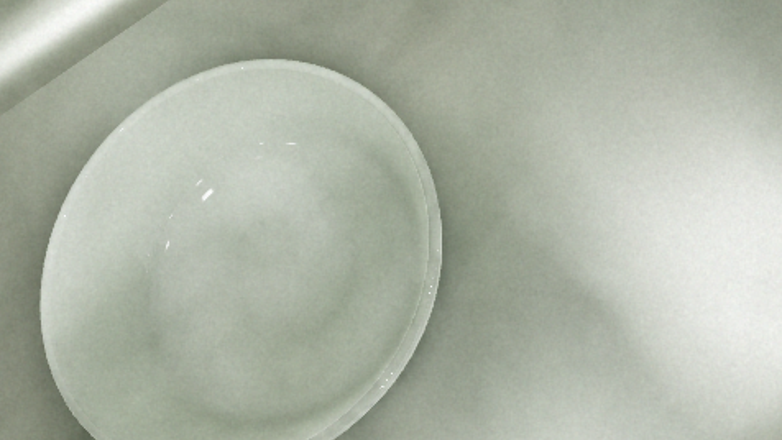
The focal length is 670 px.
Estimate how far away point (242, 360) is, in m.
0.219
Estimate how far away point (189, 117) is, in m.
0.220
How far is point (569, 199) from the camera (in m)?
0.228
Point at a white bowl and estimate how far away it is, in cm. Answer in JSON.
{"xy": [276, 176], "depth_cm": 23.9}
